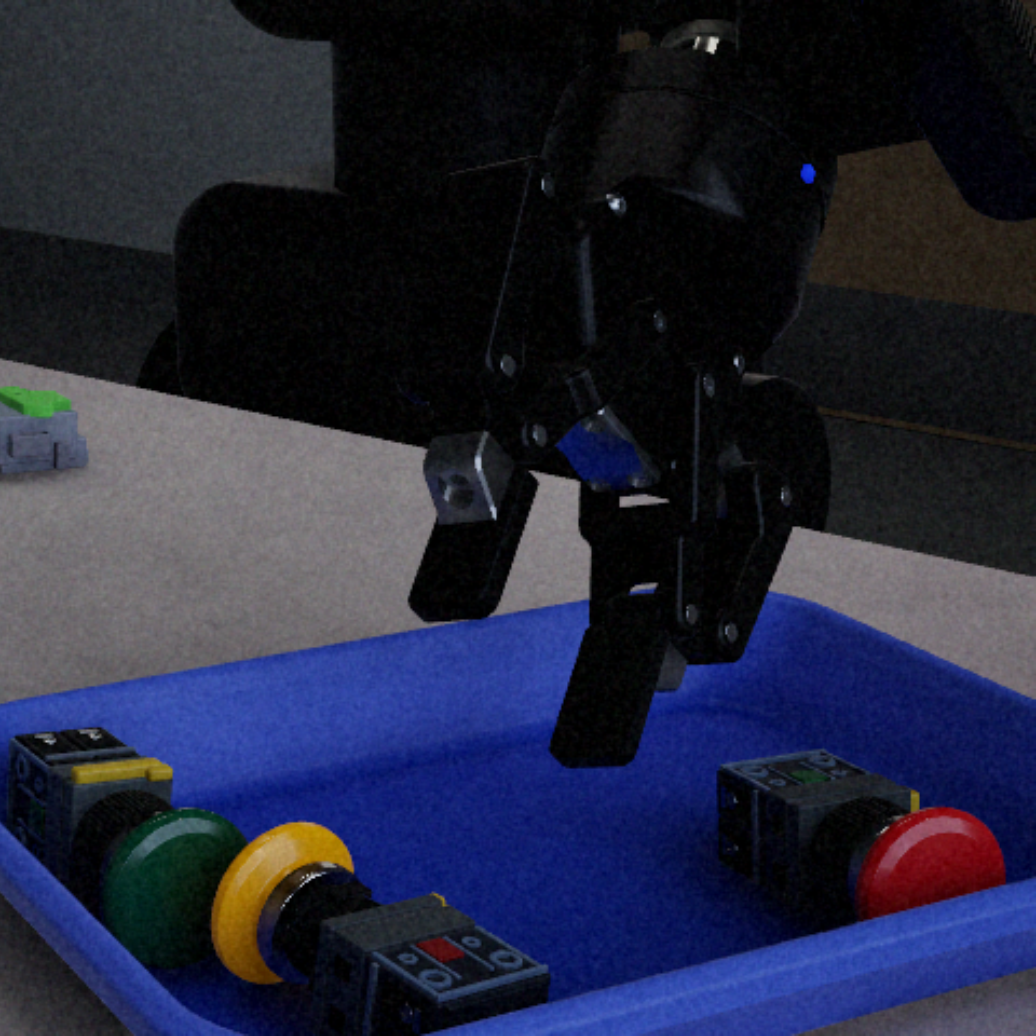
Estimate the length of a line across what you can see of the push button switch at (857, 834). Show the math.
Physical size ≈ 3.6 cm
Endpoints: (825, 908), (883, 777)
Size in the image = √((883 - 825)² + (908 - 777)²) = 143 px
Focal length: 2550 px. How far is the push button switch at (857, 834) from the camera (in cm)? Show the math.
Depth = focal length · physical size / size in the image = 2550 · 3.6 / 143 = 64.2 cm
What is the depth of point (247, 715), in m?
0.70
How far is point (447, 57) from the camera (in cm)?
117.3
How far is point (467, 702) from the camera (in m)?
0.73
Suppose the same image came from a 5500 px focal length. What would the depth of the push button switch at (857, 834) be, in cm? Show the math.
Depth = focal length · physical size / size in the image = 5500 · 3.6 / 143 = 138.5 cm
